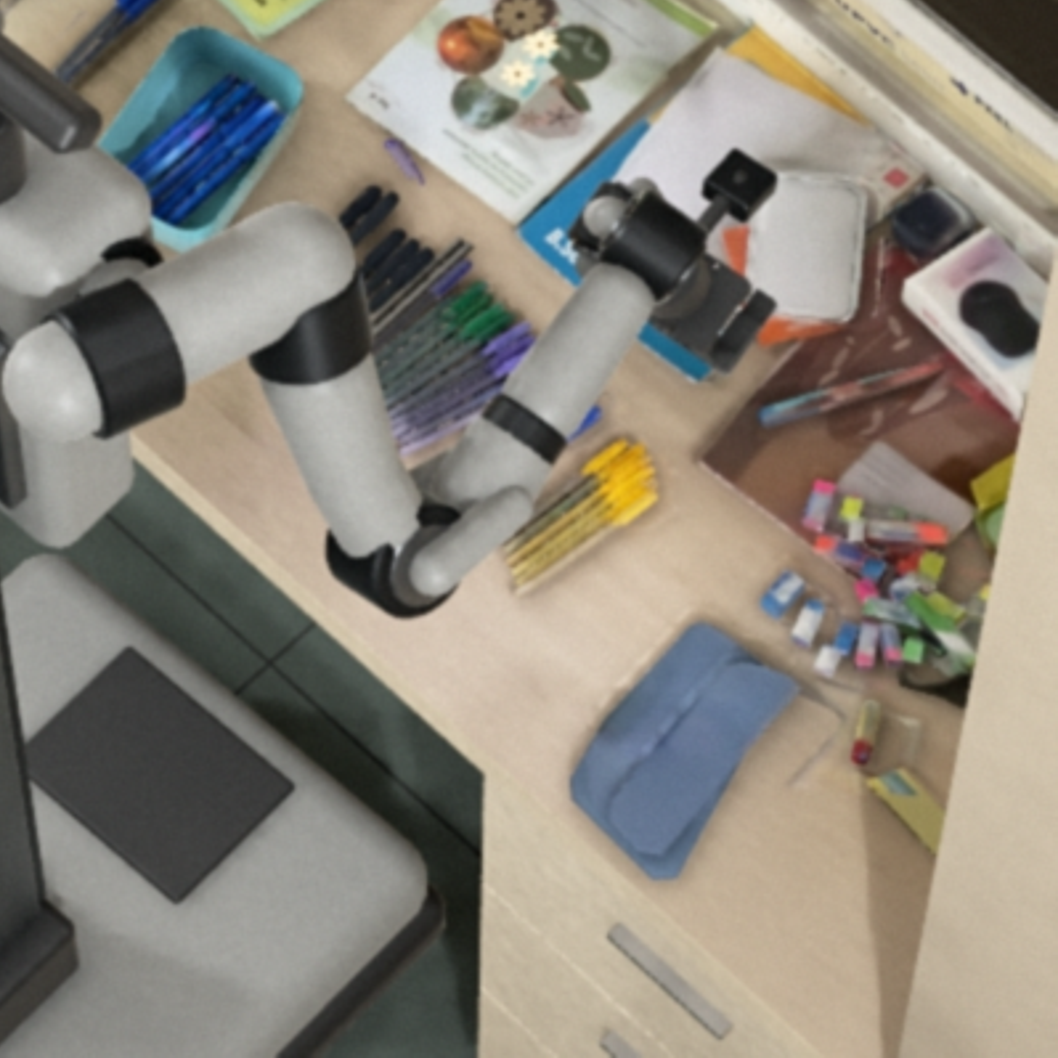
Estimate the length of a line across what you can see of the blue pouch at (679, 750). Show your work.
Physical size ~ 10.3 cm
Edge pixels: (615, 708), (728, 782)
Size in the image = sqrt((728 - 615)**2 + (782 - 708)**2) = 135 px
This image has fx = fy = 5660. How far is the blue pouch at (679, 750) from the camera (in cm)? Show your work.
Distance = focal length * physical size / size in the image = 5660 * 10.3 / 135 = 431.8 cm
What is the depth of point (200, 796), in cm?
483.3
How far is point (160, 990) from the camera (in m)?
4.757
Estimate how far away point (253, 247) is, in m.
3.808
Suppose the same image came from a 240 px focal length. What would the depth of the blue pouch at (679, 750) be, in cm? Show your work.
Distance = focal length * physical size / size in the image = 240 * 10.3 / 135 = 18.3 cm
